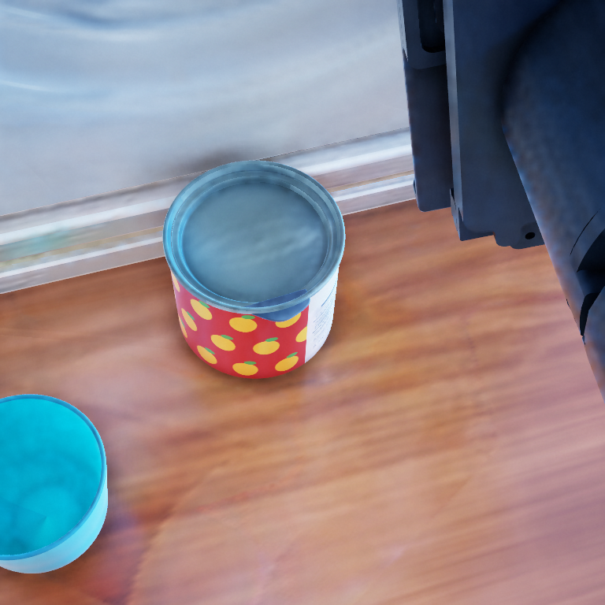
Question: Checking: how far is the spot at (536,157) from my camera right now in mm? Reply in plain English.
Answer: 170 millimetres.

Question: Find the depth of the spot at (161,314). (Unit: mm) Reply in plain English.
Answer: I'd say 385 millimetres.

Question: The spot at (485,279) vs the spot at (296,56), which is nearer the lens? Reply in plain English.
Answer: The spot at (296,56) is in front.

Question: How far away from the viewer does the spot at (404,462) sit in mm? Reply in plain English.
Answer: I'd estimate 357 millimetres.

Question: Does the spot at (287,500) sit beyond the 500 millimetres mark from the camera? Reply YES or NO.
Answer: NO

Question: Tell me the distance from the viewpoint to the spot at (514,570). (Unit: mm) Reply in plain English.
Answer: 337 millimetres.

